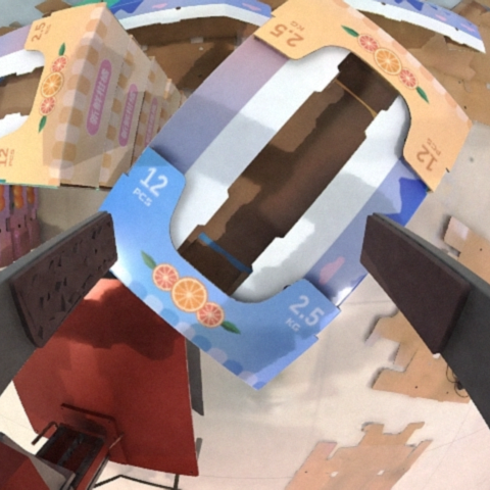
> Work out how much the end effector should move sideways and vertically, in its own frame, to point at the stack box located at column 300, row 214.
3.0 inches right / 2.1 inches down.
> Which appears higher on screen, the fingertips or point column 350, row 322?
The fingertips.
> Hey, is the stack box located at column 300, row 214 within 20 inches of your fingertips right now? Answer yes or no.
Yes.
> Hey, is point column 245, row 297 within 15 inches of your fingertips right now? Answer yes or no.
Yes.
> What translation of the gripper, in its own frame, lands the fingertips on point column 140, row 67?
6.5 inches left / 6.7 inches up / 14.2 inches forward.
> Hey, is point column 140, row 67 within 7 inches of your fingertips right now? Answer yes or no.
No.
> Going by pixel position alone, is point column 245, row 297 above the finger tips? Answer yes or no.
No.
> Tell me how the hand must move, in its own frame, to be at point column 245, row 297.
0.3 inches right / 4.3 inches down / 5.2 inches forward.
